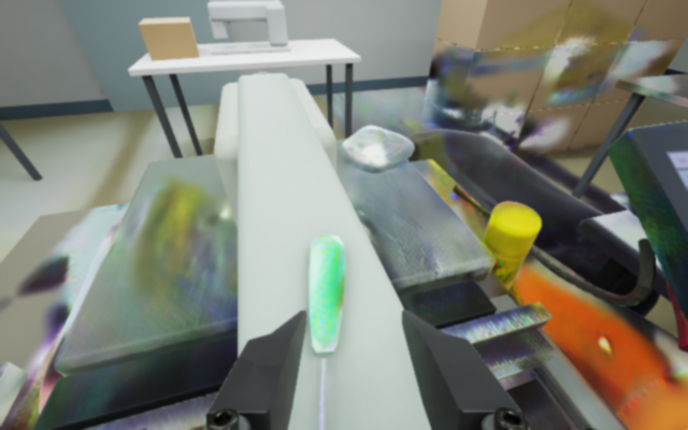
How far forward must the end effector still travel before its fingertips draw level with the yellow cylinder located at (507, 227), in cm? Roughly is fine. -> ~32 centimeters
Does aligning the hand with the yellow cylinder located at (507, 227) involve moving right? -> yes
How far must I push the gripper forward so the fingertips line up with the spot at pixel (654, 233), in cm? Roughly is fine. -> ~17 centimeters
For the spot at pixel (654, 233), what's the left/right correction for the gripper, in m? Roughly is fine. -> 0.30 meters to the right
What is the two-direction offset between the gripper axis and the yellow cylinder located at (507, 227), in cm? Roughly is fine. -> 24 centimeters to the right, then 2 centimeters down
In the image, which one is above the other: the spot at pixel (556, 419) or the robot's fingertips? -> the robot's fingertips
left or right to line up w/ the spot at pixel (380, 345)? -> right
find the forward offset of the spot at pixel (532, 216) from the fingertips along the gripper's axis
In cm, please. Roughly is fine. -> ~34 centimeters
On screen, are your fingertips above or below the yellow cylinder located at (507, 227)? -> below
